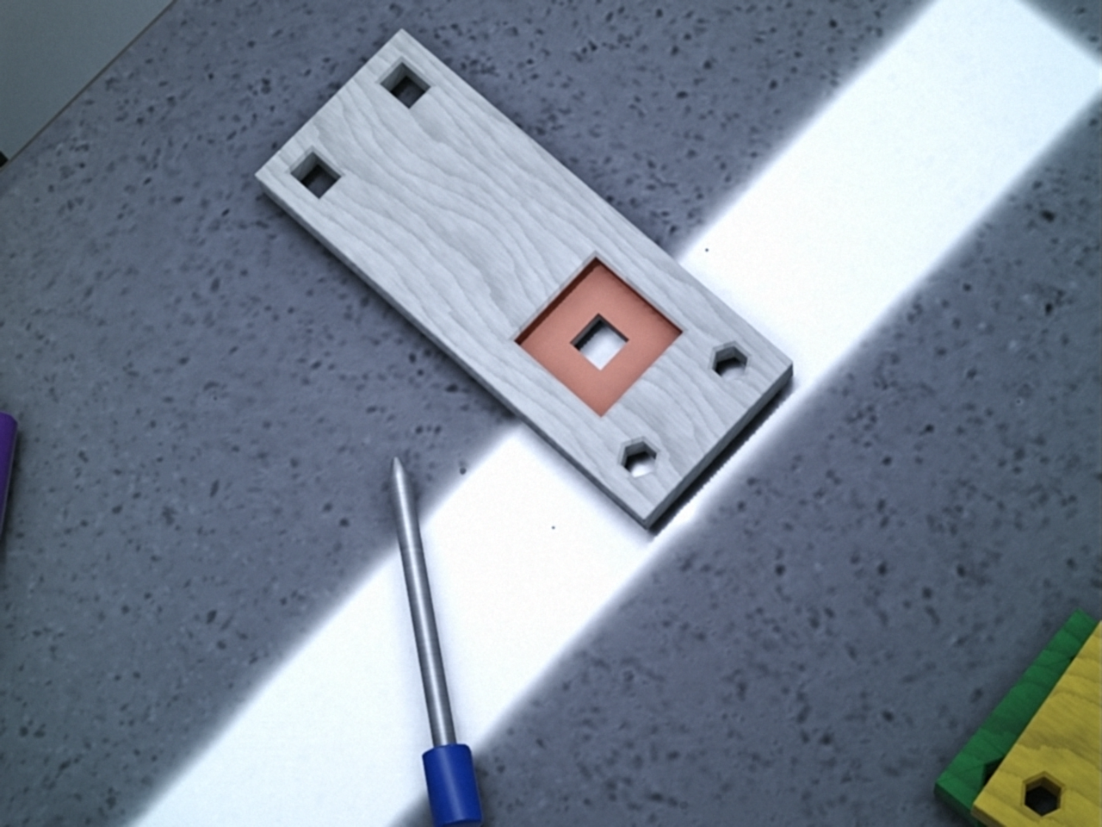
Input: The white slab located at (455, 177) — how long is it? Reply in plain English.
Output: The real-world length of the white slab located at (455, 177) comes to approximately 14.1 cm.
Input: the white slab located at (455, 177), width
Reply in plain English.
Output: Edge to edge, the white slab located at (455, 177) spans 5.7 cm.
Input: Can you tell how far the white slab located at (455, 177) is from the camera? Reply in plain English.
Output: The range from the camera to the white slab located at (455, 177) is 77.2 cm.
